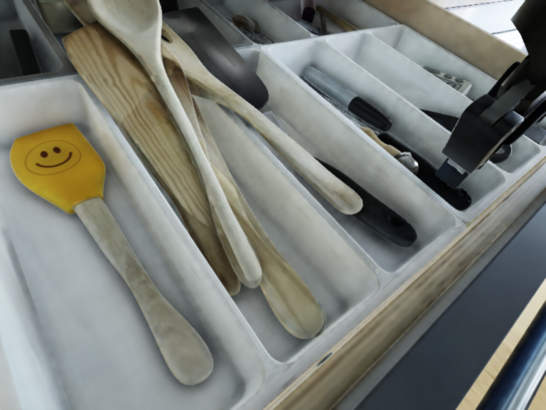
<question>how far the wooden utensil near x=301, y=157 from the wooden stirring spoon near x=124, y=18
Use metres. Number only.</question>
<answer>0.191</answer>
<question>How do the grey marker near x=318, y=78 and the yellow smiley spatula near x=41, y=164 compare, which is closer to the camera?</question>
<answer>yellow smiley spatula</answer>
<question>Work out which of the wooden utensil near x=301, y=157 and pixel x=394, y=23 is closer to the camera.</question>
<answer>wooden utensil near x=301, y=157</answer>
<question>What's the depth to pixel x=404, y=156 in metres? Number only.</question>
<answer>0.293</answer>
<question>Camera-to-wooden stirring spoon near x=124, y=18 range in metres? Number only.</question>
<answer>0.265</answer>
